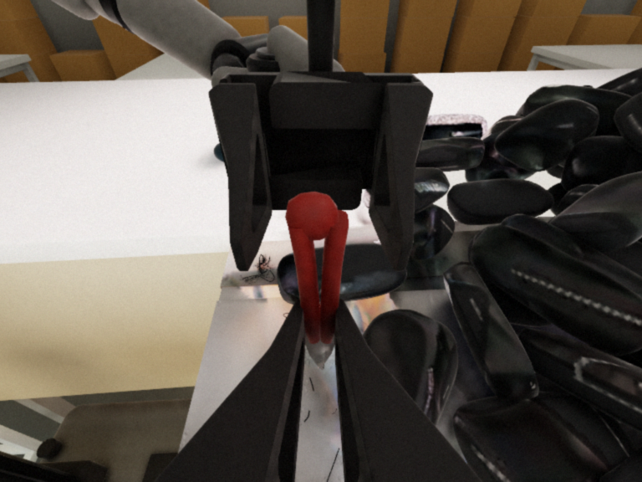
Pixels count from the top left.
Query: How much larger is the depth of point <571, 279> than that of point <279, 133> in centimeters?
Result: 7.2 cm
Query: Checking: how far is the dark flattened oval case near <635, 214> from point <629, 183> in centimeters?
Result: 6.6 cm
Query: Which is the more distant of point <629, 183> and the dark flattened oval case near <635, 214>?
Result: Point <629, 183>
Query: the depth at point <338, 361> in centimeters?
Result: 10.5 cm
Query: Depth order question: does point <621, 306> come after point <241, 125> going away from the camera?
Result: Yes
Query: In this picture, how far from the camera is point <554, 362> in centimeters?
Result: 23.5 cm
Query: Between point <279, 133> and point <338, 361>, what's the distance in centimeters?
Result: 12.3 cm
